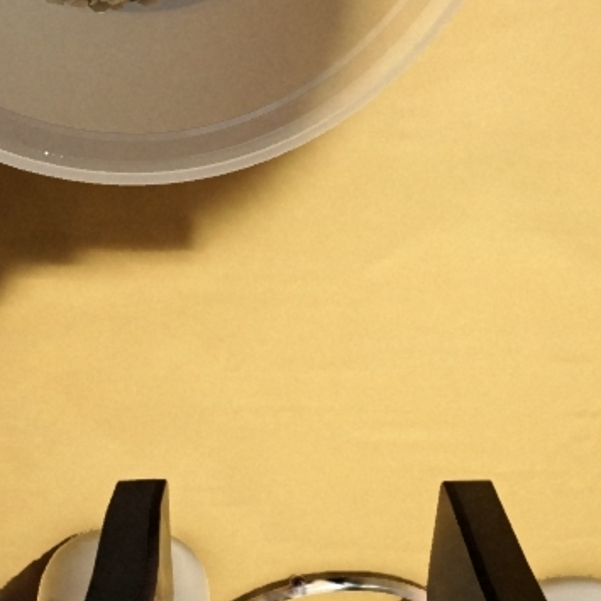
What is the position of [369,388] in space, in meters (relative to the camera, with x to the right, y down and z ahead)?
(0.026, 0.033, 0.327)

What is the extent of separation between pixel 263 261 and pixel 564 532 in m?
0.205

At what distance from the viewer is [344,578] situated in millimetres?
387

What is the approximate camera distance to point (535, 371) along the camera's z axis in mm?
332

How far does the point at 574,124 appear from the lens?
273mm

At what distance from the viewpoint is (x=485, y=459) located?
1.175 feet

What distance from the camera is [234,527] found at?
0.366 m

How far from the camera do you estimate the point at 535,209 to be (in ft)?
0.949

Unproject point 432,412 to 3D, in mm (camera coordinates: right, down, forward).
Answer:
(50, 43, 338)

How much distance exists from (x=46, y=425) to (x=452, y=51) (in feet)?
0.617

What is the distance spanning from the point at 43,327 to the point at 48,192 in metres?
0.051

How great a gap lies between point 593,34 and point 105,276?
0.520 ft

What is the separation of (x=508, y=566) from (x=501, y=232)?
0.670 feet

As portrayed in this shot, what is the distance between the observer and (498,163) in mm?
278

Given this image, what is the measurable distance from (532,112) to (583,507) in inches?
7.59

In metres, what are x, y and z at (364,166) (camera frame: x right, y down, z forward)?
(0.019, -0.039, 0.273)

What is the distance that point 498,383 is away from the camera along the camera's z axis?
33.3 centimetres

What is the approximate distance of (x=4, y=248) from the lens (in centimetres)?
27.3
